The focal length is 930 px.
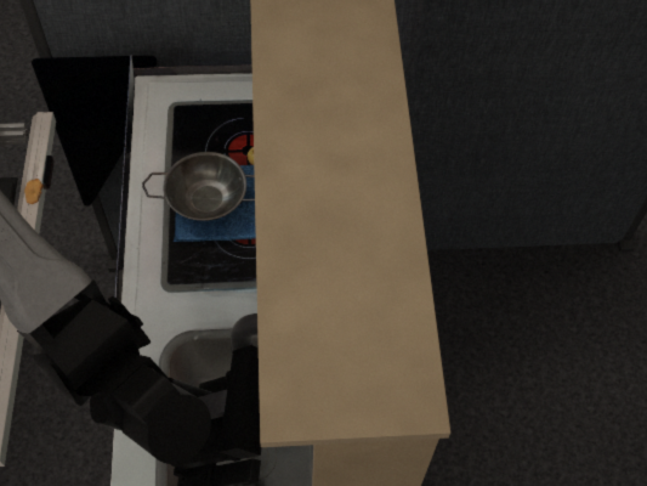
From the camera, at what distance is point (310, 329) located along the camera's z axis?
22.85 inches

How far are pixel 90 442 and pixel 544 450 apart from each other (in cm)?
80.6

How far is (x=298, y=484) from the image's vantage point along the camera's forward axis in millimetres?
1030

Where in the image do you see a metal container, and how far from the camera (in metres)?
(192, 193), 1.131 metres

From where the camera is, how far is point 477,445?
1.652 metres

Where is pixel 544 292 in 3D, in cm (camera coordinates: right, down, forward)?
(43.4, 9.7, 181.3)

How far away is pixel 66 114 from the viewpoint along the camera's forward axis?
141.9 centimetres

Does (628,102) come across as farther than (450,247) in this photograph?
No

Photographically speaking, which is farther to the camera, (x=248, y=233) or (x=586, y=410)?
(x=586, y=410)

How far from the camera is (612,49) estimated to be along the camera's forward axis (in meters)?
1.366

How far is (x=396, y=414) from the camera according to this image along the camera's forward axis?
0.553m

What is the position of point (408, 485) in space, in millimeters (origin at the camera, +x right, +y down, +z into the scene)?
(62, 177, 677)

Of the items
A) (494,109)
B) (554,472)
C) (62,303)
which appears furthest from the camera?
(554,472)

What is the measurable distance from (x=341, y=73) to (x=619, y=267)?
51.42 inches

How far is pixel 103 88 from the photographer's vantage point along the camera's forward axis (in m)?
1.371

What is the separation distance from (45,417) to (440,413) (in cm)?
126.3

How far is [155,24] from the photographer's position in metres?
1.274

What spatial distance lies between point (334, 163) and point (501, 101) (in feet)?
2.862
